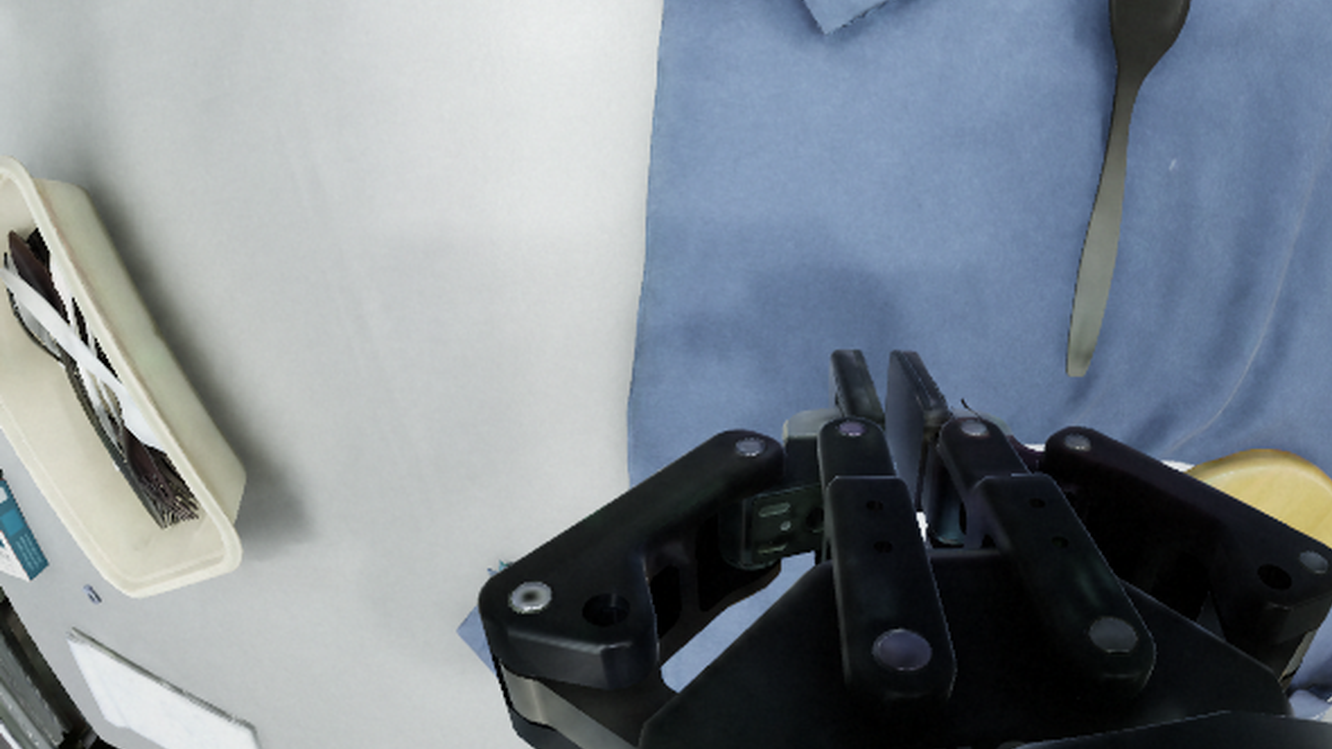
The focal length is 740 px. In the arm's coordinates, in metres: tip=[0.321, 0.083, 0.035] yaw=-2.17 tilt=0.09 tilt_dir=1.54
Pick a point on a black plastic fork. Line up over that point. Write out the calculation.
Black plastic fork: at (1134, 7)
Where the gripper would land: (852, 276)
Offset right in the image ≈ 0.079 m
Offset up in the image ≈ 0.097 m
Image right, in the arm's axes = (cos(yaw), sin(yaw)) = (cos(-2.17), sin(-2.17)) = (-0.564, -0.826)
Image up, in the arm's axes = (-sin(yaw), cos(yaw)) = (0.826, -0.564)
Move = offset right × image right + offset up × image up = 0.079 × (-0.564, -0.826) + 0.097 × (0.826, -0.564) = (0.036, -0.120) m
Goal = tip + move = (0.321, 0.083) + (0.036, -0.120) = (0.357, -0.037) m
Distance to move = √(0.036² + (-0.120)²) = 0.125 m
Lined up to begin with (within 0.02 m)? 0.125 ≥ 0.02, so no
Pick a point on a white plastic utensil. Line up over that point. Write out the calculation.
White plastic utensil: at (44, 312)
Where the gripper would land: (852, 276)
Offset right in the image ≈ -0.379 m
Offset up in the image ≈ -0.001 m
Image right, in the arm's axes = (cos(yaw), sin(yaw)) = (cos(-2.17), sin(-2.17)) = (-0.564, -0.826)
Image up, in the arm's axes = (-sin(yaw), cos(yaw)) = (0.826, -0.564)
Move = offset right × image right + offset up × image up = -0.379 × (-0.564, -0.826) + (-0.001) × (0.826, -0.564) = (0.213, 0.314) m
Goal = tip + move = (0.321, 0.083) + (0.213, 0.314) = (0.534, 0.397) m
Distance to move = √(0.213² + 0.314²) = 0.379 m
Lined up to begin with (within 0.02 m)? 0.379 ≥ 0.02, so no
